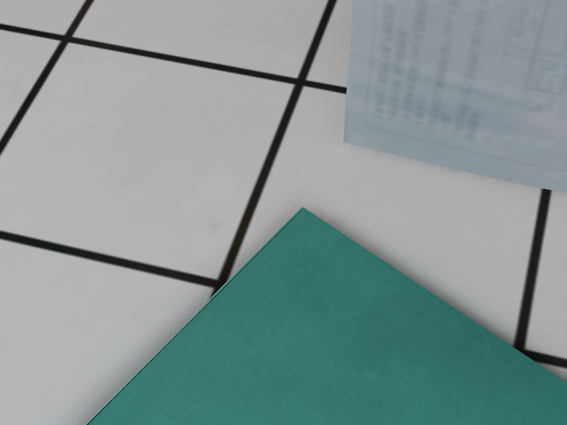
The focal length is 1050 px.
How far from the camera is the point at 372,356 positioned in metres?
0.316

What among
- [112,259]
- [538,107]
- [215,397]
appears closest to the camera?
[538,107]

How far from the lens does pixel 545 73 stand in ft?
0.868

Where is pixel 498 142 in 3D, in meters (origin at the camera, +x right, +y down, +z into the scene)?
(0.059, -0.019, 0.289)

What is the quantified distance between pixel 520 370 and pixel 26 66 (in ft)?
0.761

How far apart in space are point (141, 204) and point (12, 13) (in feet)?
0.402

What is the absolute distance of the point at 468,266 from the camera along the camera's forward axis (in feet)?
1.170

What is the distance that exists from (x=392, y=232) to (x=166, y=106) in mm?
105

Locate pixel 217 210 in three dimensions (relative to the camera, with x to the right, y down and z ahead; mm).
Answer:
(-24, -1, 375)

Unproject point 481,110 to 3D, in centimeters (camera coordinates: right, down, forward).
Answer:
(5.3, -2.7, 28.2)

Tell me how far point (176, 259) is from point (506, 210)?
0.117 meters

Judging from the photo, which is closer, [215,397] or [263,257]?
[215,397]

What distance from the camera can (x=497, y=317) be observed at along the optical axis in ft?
1.128

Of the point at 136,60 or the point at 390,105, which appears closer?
the point at 390,105

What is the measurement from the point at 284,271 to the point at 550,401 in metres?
0.090

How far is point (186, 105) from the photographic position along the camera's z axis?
1.338 feet

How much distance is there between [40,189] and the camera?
1.257ft

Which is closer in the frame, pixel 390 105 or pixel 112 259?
pixel 390 105

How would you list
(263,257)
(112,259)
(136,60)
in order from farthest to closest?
(136,60) → (112,259) → (263,257)

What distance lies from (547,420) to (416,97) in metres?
0.103

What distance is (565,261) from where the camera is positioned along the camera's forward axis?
0.357 meters

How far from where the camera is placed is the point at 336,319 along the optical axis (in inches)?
12.71

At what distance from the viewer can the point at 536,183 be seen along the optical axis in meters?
0.299
